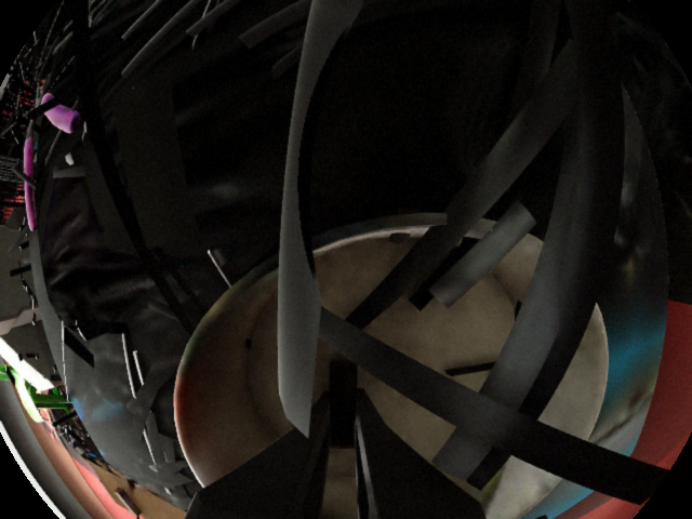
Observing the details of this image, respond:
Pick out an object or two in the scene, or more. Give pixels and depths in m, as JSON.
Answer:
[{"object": "scattered black strips", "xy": [168, 349], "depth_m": 0.122}, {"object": "pink handled pliers", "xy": [77, 123], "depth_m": 0.092}]

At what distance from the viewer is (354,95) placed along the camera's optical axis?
72 millimetres

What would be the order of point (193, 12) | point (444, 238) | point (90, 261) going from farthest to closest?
point (90, 261), point (193, 12), point (444, 238)

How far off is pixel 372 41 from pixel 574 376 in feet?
0.47

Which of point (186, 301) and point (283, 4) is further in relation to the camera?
point (186, 301)

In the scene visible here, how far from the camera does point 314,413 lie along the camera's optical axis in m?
0.08

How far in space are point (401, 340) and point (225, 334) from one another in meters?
0.08

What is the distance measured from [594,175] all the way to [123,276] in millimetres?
186

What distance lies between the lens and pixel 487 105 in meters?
0.07

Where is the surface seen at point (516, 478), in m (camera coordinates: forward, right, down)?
(0.079, 0.082, 0.106)

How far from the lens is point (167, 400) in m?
0.13

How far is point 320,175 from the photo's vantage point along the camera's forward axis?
0.10 m

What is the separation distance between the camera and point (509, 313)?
4.52 inches

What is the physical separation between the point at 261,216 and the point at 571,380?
0.15m

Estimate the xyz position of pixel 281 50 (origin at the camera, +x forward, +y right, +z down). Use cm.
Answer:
(7.1, -2.2, -7.3)

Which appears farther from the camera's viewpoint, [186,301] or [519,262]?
[186,301]

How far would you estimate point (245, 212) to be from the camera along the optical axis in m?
0.11

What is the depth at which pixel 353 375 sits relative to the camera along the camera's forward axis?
9.6 cm
